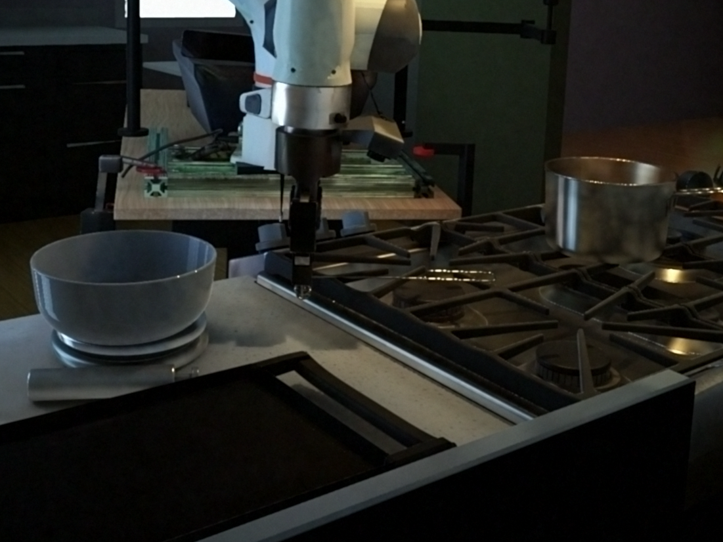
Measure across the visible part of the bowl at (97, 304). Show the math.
Actual span ≈ 16.3 cm
Edges: (34, 287), (211, 287)
Span in the image = 211 − 34 = 177 px
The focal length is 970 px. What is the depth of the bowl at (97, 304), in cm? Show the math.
Distance = focal length × actual span / span in the image = 970 × 16.3 / 177 = 89.3 cm
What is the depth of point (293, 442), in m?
0.77
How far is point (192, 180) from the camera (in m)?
1.66
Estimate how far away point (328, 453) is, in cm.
75.6
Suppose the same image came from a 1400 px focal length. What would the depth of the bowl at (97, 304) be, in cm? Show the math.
Distance = focal length × actual span / span in the image = 1400 × 16.3 / 177 = 128.9 cm
